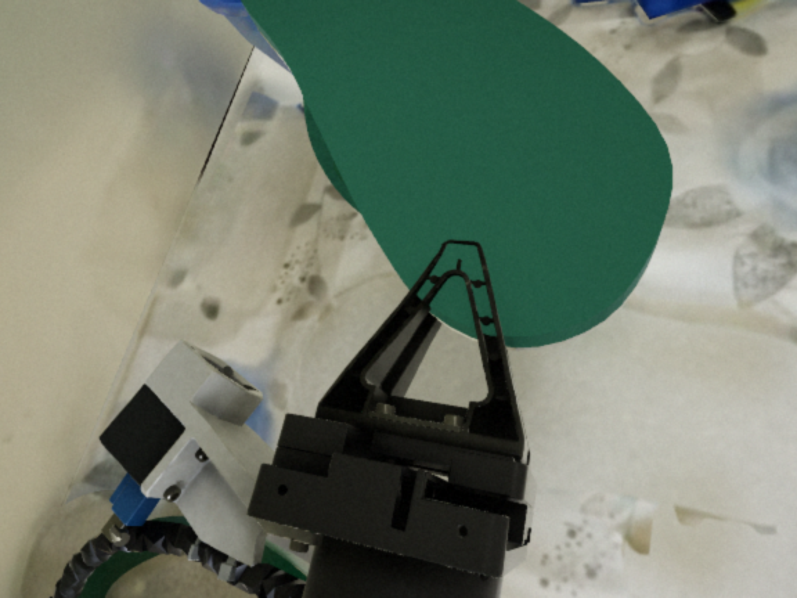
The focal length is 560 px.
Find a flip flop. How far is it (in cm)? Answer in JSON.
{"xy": [455, 136], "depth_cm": 21.6}
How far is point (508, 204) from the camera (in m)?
0.199
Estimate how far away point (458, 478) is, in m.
0.151
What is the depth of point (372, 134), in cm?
22.6
